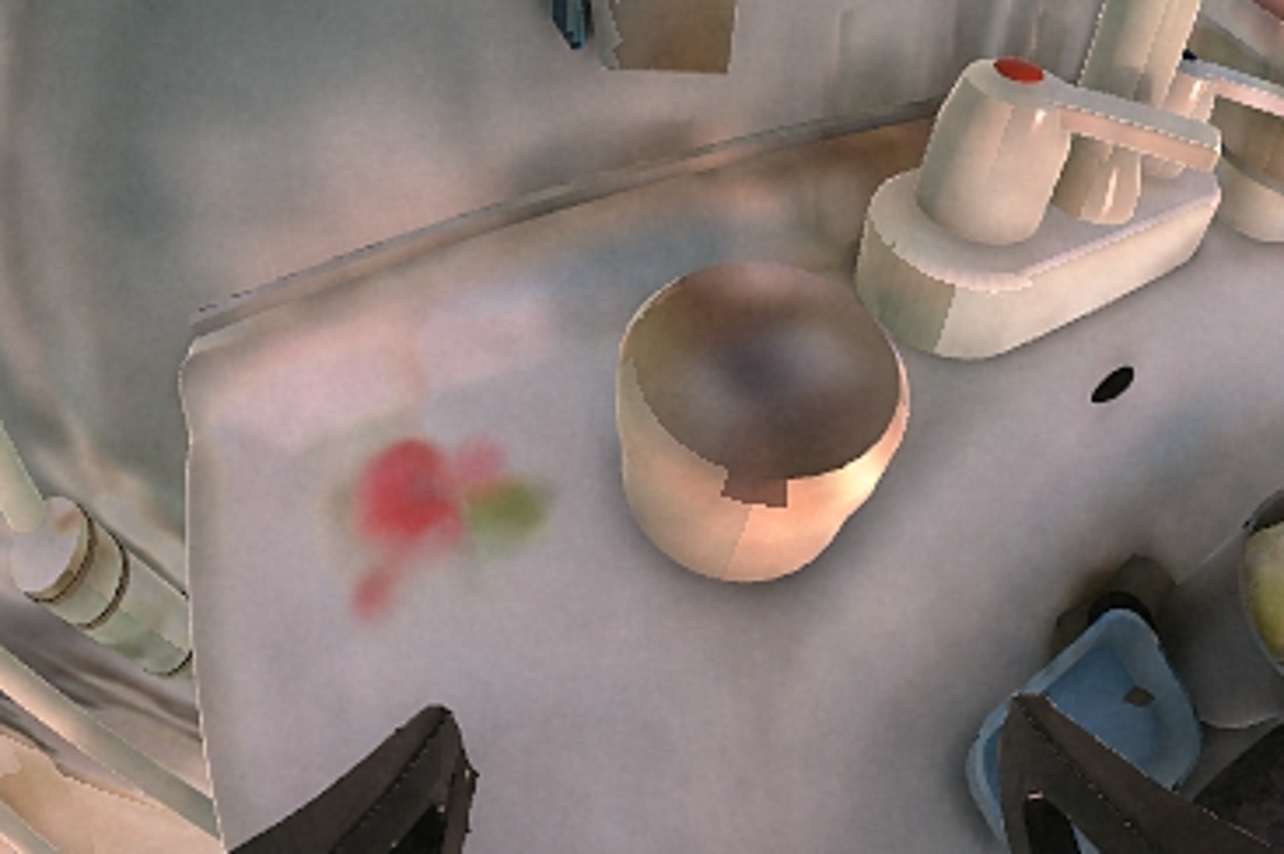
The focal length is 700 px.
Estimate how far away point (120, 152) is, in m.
0.13
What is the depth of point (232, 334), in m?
0.17
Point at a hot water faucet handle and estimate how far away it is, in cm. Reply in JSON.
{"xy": [991, 183], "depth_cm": 17.5}
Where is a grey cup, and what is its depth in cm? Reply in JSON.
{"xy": [1254, 687], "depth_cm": 18.1}
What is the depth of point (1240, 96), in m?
0.19
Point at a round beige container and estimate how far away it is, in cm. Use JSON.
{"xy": [788, 404], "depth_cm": 13.4}
